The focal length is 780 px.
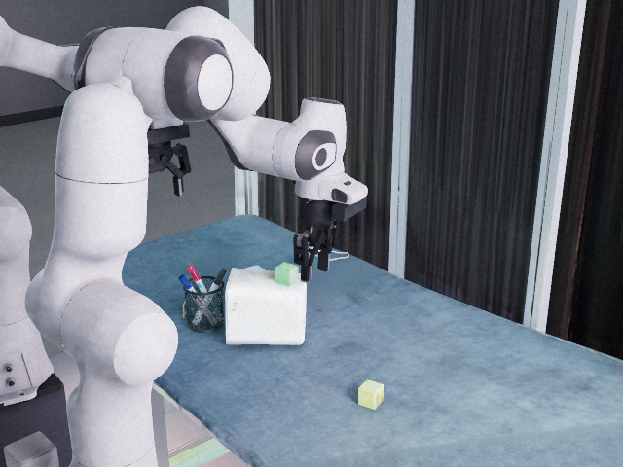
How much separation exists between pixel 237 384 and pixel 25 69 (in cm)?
70.3

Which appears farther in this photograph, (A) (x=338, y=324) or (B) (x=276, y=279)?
(A) (x=338, y=324)

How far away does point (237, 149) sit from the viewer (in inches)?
52.63

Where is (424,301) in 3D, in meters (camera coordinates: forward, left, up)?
(1.802, -0.262, -0.157)

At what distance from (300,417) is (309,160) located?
0.458 m

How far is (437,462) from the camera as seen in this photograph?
4.143 feet

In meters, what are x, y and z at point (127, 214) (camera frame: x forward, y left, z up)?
(0.933, 0.221, 0.023)

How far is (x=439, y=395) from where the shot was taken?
144.2 cm

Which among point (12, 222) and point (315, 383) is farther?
point (315, 383)

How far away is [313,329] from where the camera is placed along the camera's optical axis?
5.518ft

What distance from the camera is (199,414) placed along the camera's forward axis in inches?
55.08

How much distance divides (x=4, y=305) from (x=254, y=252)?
0.797 meters

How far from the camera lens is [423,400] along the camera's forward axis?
1428mm

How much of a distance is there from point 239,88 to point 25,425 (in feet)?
2.671

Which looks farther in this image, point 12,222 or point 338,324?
point 338,324

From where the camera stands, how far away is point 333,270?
1.964 meters

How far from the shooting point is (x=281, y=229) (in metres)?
2.237

